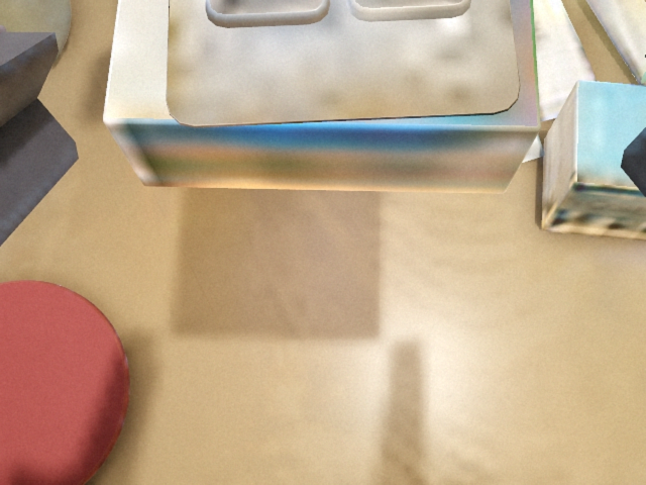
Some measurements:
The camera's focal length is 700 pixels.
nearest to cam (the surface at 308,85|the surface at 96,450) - the surface at 308,85
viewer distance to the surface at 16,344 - 11 in
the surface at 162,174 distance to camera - 5 in
